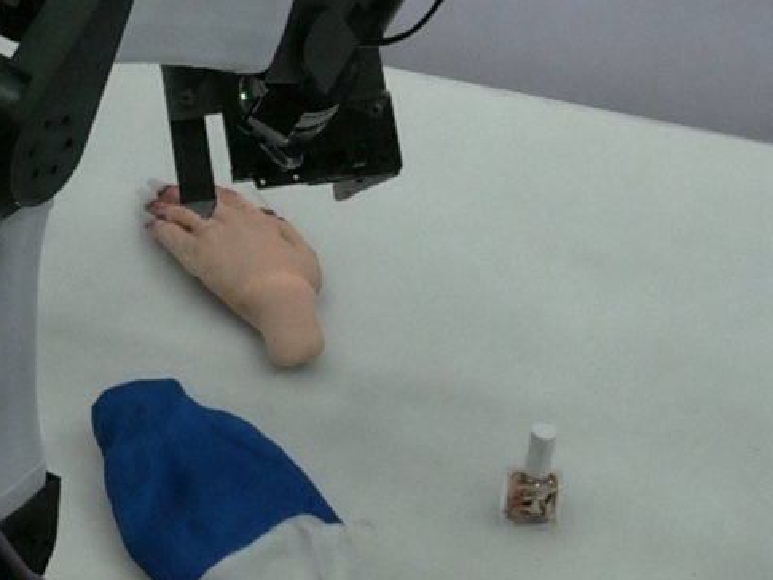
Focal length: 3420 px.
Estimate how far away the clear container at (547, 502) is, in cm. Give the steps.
Physical size ≈ 3.7 cm
Edges: (500, 496), (562, 499)
Size in the image = √((562 - 500)² + (499 - 496)²) = 62 px
Distance = focal length × physical size / size in the image = 3420 × 3.7 / 62 = 204.1 cm
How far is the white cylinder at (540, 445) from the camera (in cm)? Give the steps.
Physical size ≈ 3.3 cm
Edges: (534, 477), (545, 423)
Size in the image = √((545 - 534)² + (477 - 423)²) = 55 px
Distance = focal length × physical size / size in the image = 3420 × 3.3 / 55 = 205.2 cm
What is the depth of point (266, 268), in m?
2.20
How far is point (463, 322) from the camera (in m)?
2.23
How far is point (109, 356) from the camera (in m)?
2.16
